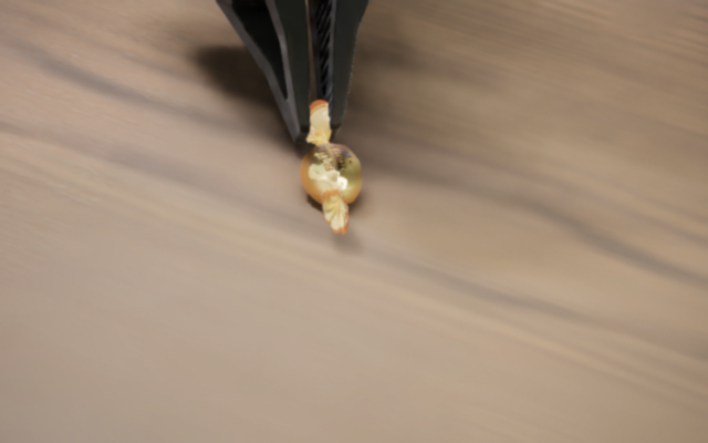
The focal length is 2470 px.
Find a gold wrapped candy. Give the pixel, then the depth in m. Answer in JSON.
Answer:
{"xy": [342, 185], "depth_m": 0.833}

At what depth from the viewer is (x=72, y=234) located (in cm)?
80.9

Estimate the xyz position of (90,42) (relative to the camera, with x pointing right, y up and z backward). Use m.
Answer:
(-0.098, 0.066, -0.917)

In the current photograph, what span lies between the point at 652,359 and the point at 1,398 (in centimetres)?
20.7

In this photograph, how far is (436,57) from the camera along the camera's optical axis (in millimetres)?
939

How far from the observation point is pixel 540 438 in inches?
29.36

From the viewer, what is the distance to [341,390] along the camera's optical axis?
0.754 m

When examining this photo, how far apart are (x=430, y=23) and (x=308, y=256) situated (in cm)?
17.7

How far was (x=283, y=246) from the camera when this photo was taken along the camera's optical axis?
818 mm

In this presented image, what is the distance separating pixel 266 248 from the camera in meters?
0.815

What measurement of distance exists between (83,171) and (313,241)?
0.085 metres

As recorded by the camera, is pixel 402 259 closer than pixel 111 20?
Yes

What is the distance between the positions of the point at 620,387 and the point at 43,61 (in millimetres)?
259

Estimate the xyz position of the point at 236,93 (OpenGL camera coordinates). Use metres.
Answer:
(-0.043, 0.046, -0.898)

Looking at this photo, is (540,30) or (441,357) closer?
(441,357)

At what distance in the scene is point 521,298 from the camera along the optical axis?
80.8 cm

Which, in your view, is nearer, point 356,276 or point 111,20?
point 356,276

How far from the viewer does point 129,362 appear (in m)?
0.754
